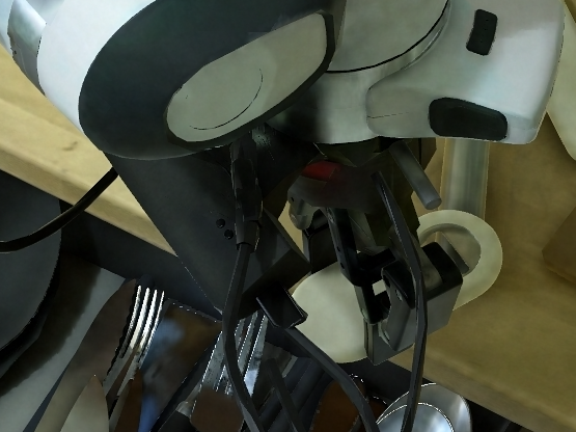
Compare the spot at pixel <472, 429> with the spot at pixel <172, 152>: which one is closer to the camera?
The spot at pixel <172, 152>
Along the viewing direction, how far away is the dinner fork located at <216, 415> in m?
1.62 metres
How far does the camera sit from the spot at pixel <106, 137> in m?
1.13 metres
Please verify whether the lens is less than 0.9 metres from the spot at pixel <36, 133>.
No
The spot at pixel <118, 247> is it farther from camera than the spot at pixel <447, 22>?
Yes
